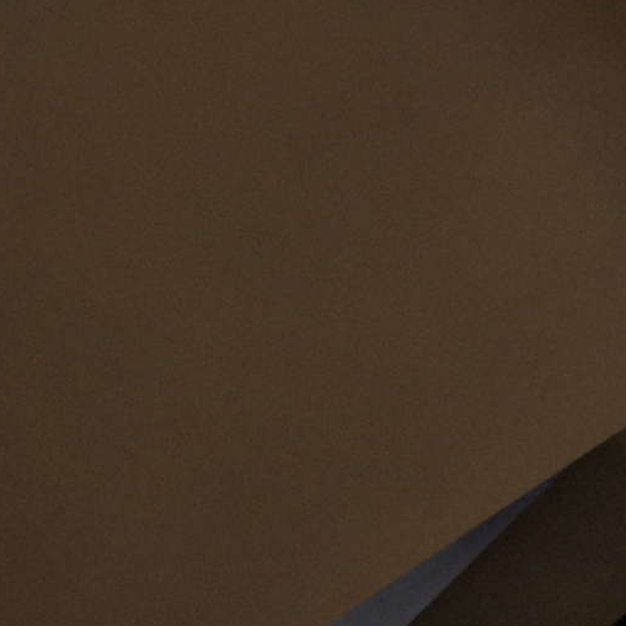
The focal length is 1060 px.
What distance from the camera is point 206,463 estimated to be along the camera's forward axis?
115 mm

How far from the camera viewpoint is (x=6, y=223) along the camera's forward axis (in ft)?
0.407

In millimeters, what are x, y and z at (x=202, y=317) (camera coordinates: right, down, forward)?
(-12, 1, 120)

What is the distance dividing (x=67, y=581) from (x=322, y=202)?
50 mm

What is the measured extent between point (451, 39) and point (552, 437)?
0.051 m

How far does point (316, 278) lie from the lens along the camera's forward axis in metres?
0.122

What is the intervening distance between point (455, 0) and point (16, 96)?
0.055 meters

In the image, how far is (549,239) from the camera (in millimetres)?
123

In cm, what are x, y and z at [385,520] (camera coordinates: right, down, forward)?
(0.8, 2.2, 11.3)

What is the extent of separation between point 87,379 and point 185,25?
0.046 metres

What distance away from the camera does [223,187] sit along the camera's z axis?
125 millimetres

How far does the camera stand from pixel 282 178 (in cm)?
12.6

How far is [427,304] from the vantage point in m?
0.121

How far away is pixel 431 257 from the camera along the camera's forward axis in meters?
0.122

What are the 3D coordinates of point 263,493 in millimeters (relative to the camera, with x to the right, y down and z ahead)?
(-5, 19, 114)

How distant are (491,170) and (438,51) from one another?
1.7 cm

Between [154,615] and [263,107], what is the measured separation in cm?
6.0

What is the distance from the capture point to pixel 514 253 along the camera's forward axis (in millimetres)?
123
